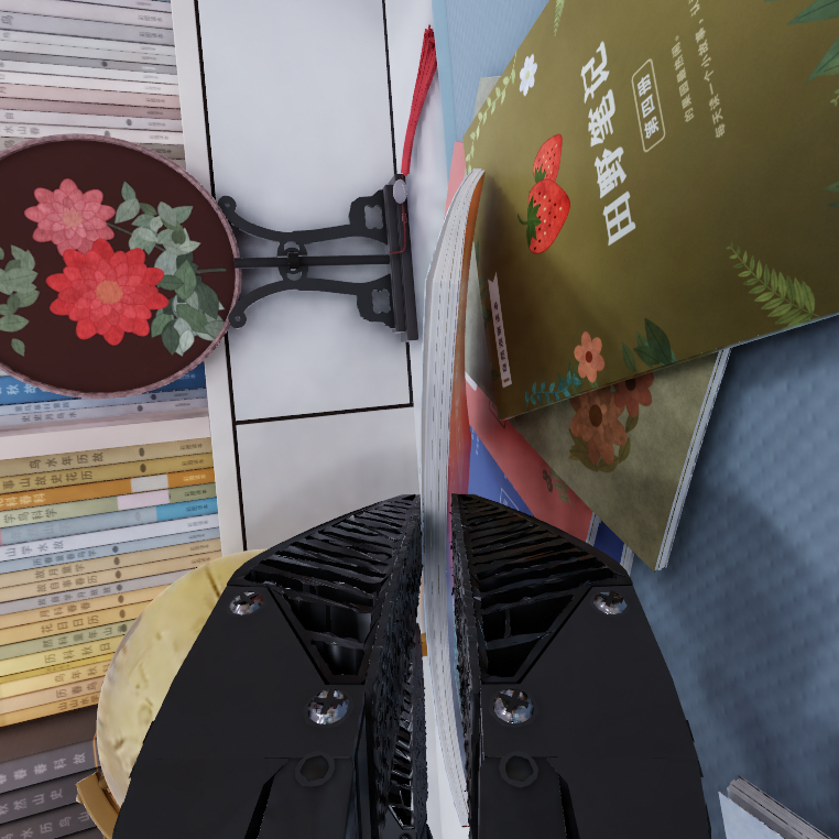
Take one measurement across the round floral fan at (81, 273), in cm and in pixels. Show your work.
Real span ≈ 21.3 cm
Opposite edges: (0, 369), (176, 163)
Span in pixels = sqrt((176 - 0)^2 + (369 - 163)^2) = 271 px
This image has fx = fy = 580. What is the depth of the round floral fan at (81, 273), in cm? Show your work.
Distance from the camera = focal length * real span / span in pixels = 580 * 21.3 / 271 = 45.6 cm
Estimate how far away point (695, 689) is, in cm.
21.8
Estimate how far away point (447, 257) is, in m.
0.120
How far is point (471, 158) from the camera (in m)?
0.326
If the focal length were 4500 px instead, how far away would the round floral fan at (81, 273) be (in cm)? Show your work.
Distance from the camera = focal length * real span / span in pixels = 4500 * 21.3 / 271 = 353.7 cm
